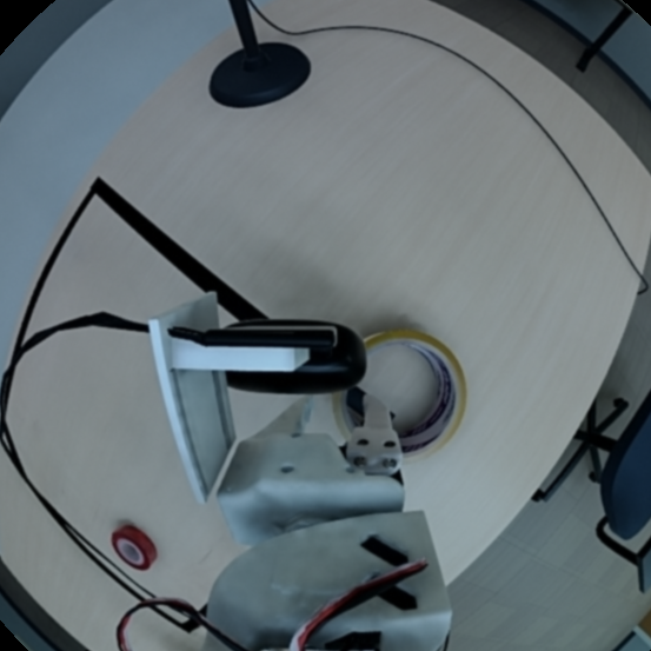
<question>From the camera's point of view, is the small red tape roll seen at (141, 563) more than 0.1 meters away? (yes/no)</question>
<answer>Yes.</answer>
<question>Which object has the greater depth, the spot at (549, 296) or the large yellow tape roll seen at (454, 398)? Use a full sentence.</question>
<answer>For the spot at (549, 296) versus the large yellow tape roll seen at (454, 398), the deeper object is the spot at (549, 296).</answer>
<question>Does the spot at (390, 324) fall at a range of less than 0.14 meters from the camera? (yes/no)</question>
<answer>No.</answer>
